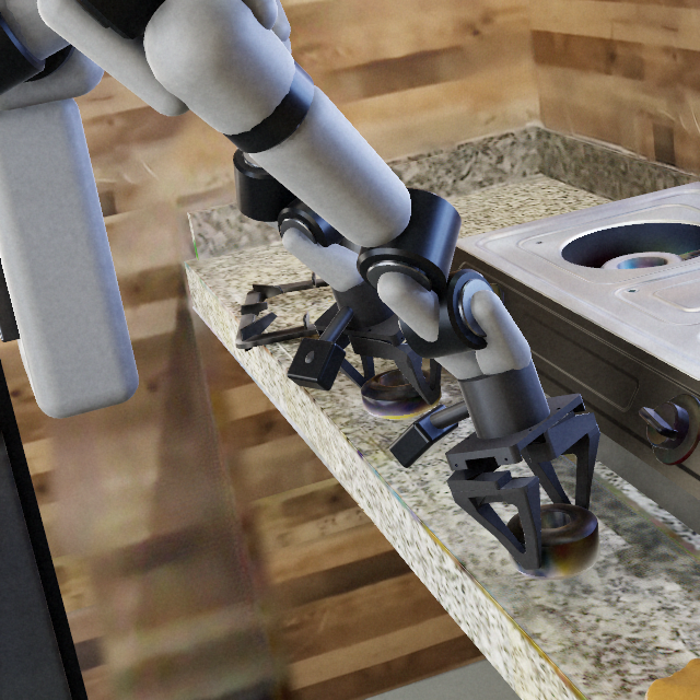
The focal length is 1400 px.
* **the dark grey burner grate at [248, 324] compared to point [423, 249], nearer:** point [423, 249]
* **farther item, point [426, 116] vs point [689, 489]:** point [426, 116]
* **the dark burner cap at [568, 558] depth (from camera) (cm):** 102
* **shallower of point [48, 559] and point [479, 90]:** point [48, 559]
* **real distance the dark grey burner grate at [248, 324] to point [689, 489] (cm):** 82
